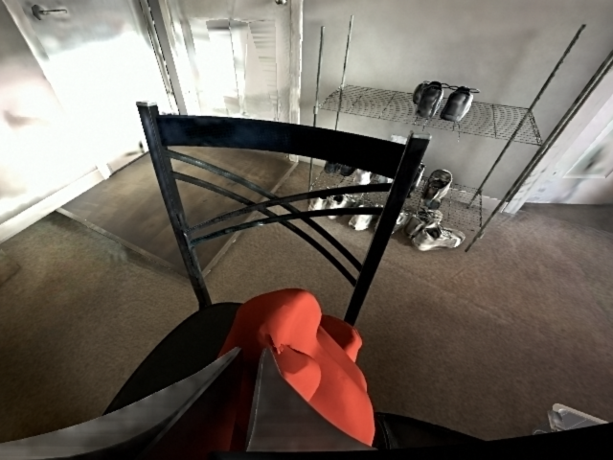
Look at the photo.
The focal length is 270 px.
1. Looking at this photo, what's the depth of the shoe rack at <571, 108>?
A: 3 feet
B: 5 feet
C: 8 feet
D: 12 feet
A
2. Which has the larger depth value, the running shoe at <428, 241> or the black chair at <397, 164>?
A: the black chair
B: the running shoe
B
3. Pick the farther one: pixel <191, 224> or pixel <490, 361>.
A: pixel <191, 224>
B: pixel <490, 361>
A
4. Say the depth of pixel <33, 248>.
A: 4 feet
B: 8 feet
C: 2 feet
D: 1 foot
A
5. depth of pixel <440, 65>
A: 3 feet
B: 2 feet
C: 1 foot
D: 5 feet
D
6. distance camera pixel <537, 86>
A: 2 feet
B: 4 feet
C: 8 feet
D: 1 foot
B
7. Compute the depth of pixel <601, 23> in camera coordinates.
A: 4 feet
B: 7 feet
A
8. How far apart, point to point, are the shoe rack at <571, 108> and the running shoe at <428, 241>?
A: 1 foot
B: 2 feet
C: 5 feet
B
